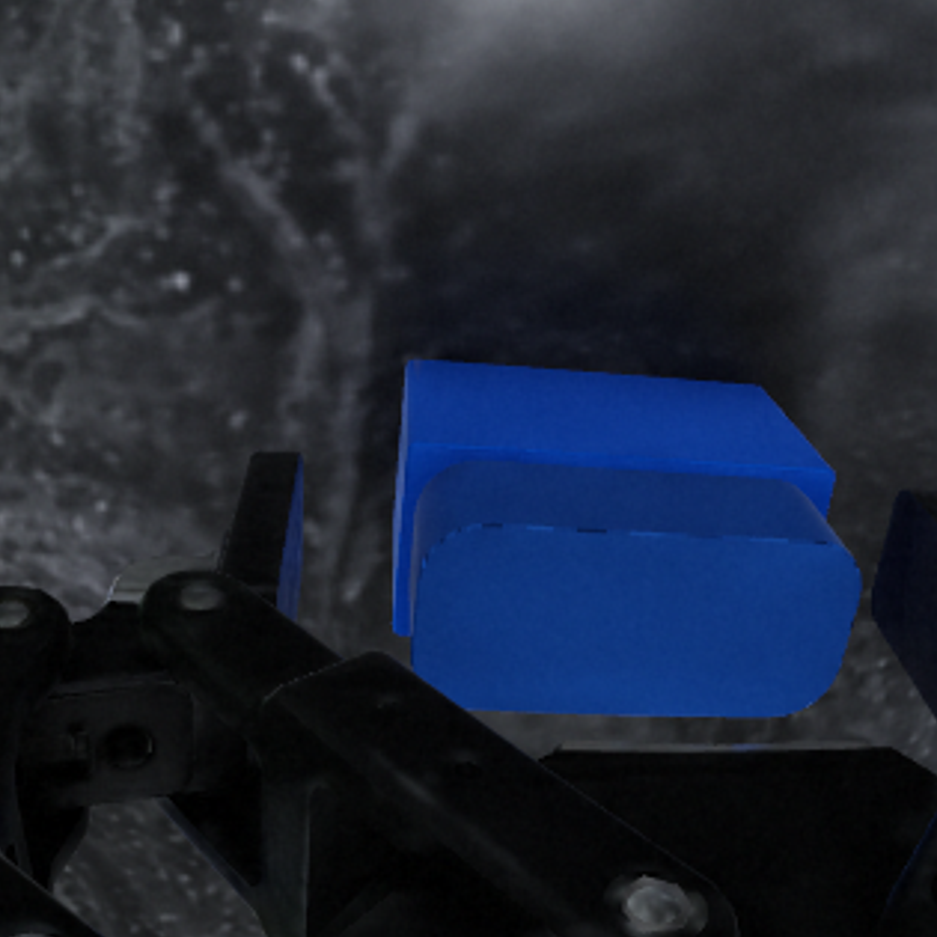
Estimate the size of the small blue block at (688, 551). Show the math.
True size ≈ 6.4 cm
Opposite edges: (392, 530), (856, 564)
Apparent size = √((856 − 392)² + (564 − 530)²) = 465 px
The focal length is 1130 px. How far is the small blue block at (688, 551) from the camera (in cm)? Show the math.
Depth = focal length × true size ÷ apparent size = 1130 × 6.4 ÷ 465 = 15.6 cm
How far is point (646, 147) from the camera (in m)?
0.18
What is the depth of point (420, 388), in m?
0.18
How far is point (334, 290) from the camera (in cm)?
18.6
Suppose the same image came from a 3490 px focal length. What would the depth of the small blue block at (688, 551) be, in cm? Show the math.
Depth = focal length × true size ÷ apparent size = 3490 × 6.4 ÷ 465 = 48.0 cm
